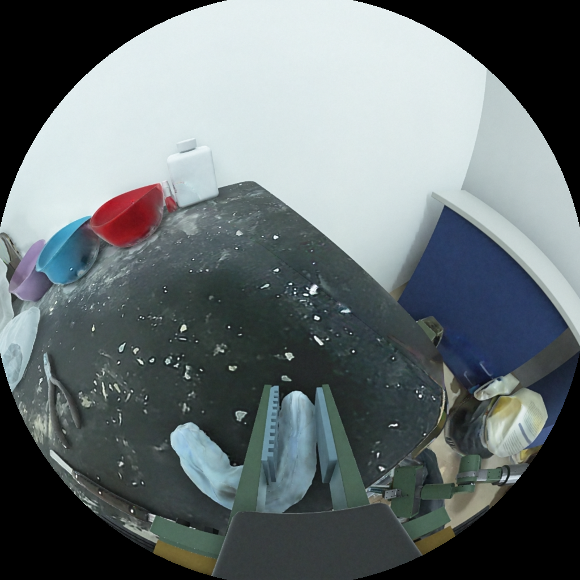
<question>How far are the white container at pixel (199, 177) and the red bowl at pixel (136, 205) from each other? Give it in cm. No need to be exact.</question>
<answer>~14 centimetres</answer>
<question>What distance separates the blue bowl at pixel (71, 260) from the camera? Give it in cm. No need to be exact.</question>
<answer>~16 centimetres</answer>
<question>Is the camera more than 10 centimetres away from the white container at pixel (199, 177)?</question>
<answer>yes</answer>
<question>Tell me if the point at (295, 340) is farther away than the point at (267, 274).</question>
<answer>no</answer>
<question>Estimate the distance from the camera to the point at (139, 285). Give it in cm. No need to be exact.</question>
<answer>~19 centimetres</answer>
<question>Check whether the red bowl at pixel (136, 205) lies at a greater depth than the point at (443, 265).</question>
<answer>no</answer>
